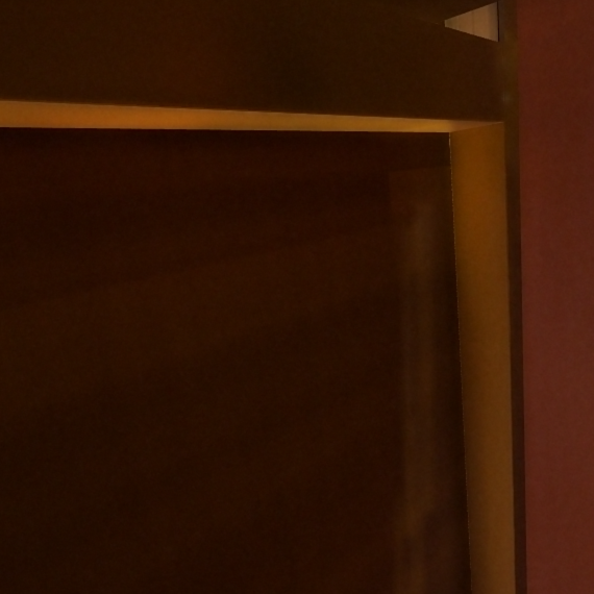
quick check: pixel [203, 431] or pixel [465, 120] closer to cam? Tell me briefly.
pixel [203, 431]
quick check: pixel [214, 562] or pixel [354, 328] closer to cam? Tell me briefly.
pixel [214, 562]
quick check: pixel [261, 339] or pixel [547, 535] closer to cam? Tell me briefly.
pixel [261, 339]
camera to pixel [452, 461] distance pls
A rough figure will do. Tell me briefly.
It's 12 inches away.
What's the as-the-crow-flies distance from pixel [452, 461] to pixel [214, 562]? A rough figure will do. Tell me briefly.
Approximately 7 inches.
